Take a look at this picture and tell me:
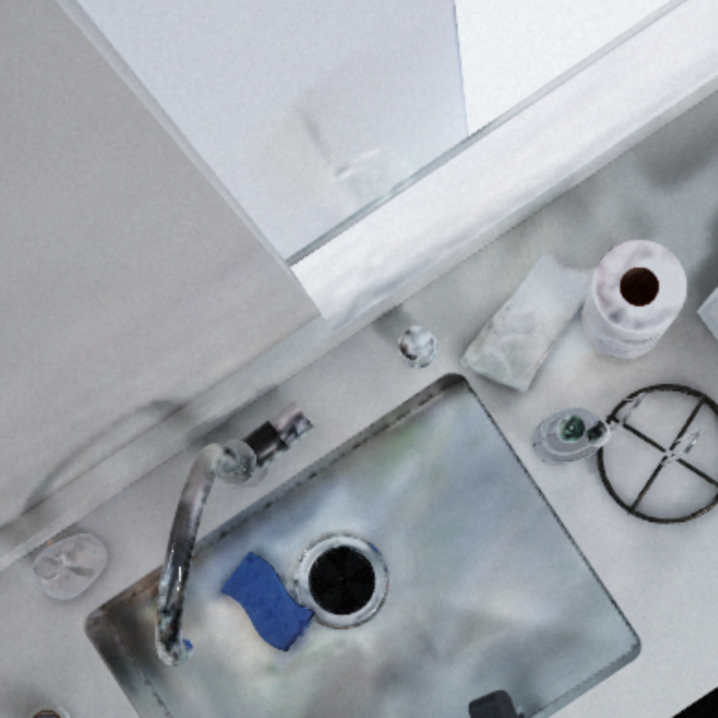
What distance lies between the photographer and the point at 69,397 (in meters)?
1.737

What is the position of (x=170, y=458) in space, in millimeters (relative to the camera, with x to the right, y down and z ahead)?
(-228, 121, 2254)

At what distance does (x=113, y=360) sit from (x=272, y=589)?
736 millimetres

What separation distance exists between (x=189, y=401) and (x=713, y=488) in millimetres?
630

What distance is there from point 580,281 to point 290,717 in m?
0.679

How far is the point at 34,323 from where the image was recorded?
1.427 metres

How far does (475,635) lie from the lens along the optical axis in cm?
236.8

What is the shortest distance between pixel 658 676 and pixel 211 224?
3.199 feet

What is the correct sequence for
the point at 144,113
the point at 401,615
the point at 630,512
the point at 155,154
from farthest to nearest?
the point at 401,615
the point at 630,512
the point at 155,154
the point at 144,113

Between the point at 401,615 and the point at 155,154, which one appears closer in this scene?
the point at 155,154

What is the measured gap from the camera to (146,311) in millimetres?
1612

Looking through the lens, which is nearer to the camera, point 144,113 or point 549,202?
point 144,113

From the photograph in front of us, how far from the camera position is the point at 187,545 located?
1865mm

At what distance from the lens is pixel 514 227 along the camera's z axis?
2248 mm

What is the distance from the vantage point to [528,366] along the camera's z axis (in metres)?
2.204

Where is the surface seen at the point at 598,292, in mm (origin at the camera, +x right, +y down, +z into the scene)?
(253, -70, 1953)

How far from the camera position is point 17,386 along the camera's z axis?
1.576 m
